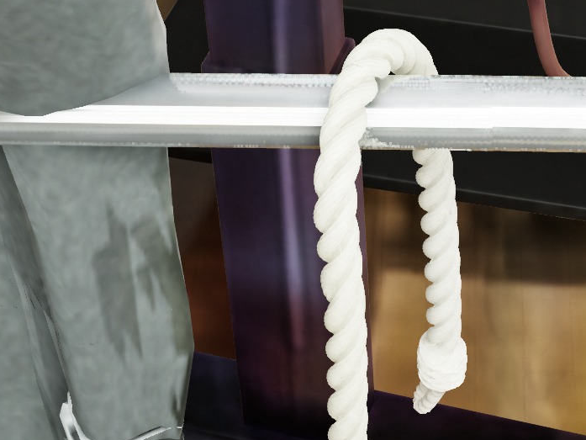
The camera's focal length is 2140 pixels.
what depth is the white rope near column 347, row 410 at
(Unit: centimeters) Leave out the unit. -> 65
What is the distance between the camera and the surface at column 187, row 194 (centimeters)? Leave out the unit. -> 187
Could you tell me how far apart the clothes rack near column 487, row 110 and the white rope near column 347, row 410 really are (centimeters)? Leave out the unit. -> 11
